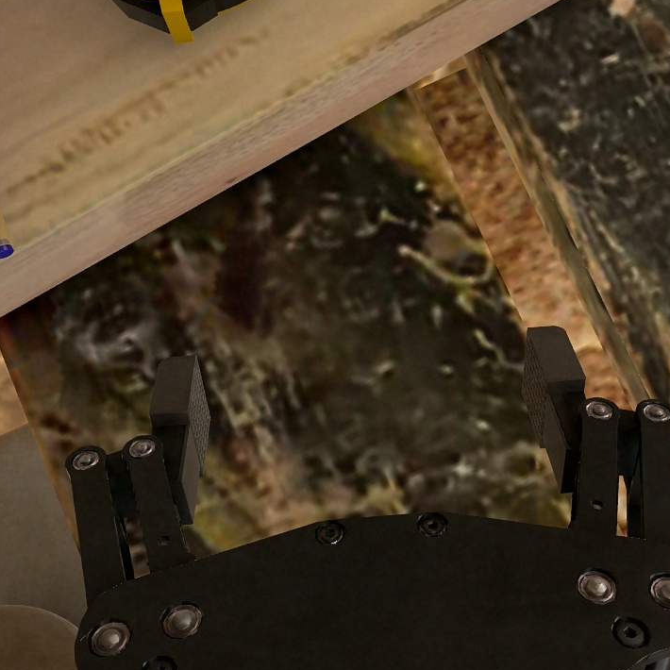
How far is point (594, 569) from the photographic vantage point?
121 mm

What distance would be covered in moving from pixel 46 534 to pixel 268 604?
71.3cm

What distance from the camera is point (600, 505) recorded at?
0.444 ft

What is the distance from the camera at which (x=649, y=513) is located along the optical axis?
13.2cm

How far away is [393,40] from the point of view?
0.846ft

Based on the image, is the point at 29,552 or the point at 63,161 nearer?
the point at 63,161

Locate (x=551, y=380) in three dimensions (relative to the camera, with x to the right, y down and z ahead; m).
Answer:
(0.042, 0.009, 0.159)

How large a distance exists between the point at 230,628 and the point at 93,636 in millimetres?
20

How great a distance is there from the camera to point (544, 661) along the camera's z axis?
0.358ft

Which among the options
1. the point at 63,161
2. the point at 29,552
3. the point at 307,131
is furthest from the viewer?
the point at 29,552

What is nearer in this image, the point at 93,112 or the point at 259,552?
the point at 259,552

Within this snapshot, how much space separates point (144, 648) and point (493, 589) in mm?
50

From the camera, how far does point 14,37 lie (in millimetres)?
259

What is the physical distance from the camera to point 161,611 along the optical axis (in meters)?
0.120

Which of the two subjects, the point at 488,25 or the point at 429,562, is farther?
the point at 488,25

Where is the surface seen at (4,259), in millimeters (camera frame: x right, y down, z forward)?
(-100, -23, 251)

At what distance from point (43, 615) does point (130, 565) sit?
59.1 centimetres

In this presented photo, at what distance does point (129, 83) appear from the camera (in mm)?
256

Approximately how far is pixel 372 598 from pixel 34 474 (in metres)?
0.722

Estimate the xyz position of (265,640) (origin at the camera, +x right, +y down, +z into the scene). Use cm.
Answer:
(-1.0, 4.3, 11.5)

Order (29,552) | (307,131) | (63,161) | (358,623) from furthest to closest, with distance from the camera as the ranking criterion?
1. (29,552)
2. (307,131)
3. (63,161)
4. (358,623)

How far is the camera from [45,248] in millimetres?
260

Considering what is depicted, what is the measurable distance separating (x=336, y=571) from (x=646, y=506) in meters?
0.052
